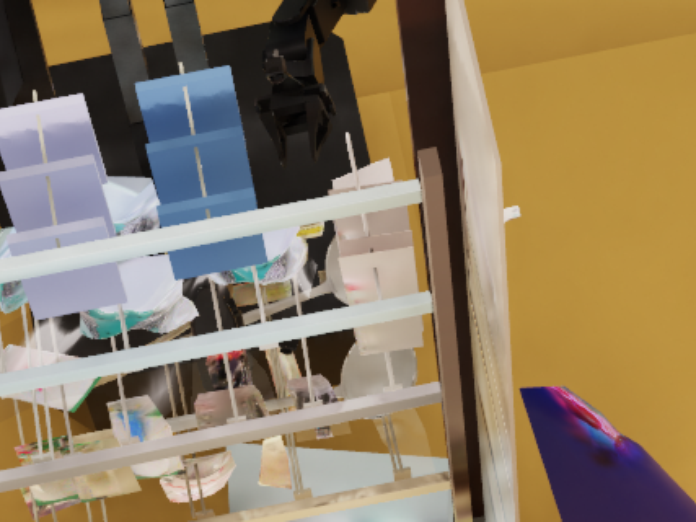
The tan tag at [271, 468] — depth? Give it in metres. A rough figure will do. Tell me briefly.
Maybe 4.5 metres.
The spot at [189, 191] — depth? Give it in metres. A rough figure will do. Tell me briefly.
Maybe 3.7 metres.
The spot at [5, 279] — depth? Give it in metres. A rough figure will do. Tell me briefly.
Maybe 3.6 metres.
